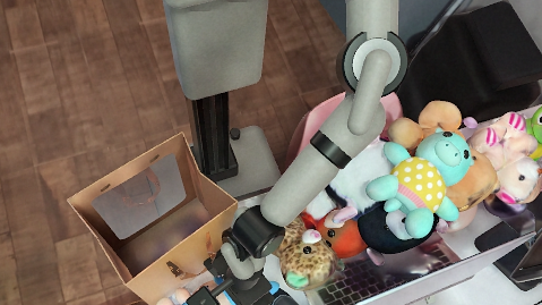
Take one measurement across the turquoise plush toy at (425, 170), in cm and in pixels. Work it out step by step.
Physical size ≈ 17.2 cm
Edge pixels: (405, 219), (442, 129)
Size in pixels = sqrt((442 - 405)^2 + (219 - 129)^2) = 97 px
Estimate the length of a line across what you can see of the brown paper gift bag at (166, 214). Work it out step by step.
Physical size ≈ 20.9 cm
Edge pixels: (106, 256), (214, 182)
Size in pixels = sqrt((214 - 106)^2 + (256 - 182)^2) = 131 px
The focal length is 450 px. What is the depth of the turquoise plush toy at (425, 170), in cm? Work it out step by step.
Distance = focal length * physical size / size in pixels = 450 * 17.2 / 97 = 79.8 cm
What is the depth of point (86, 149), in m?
1.88
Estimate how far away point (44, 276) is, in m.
1.70
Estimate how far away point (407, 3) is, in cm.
195.7
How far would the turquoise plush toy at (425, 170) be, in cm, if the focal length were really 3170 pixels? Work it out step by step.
Distance = focal length * physical size / size in pixels = 3170 * 17.2 / 97 = 562.1 cm
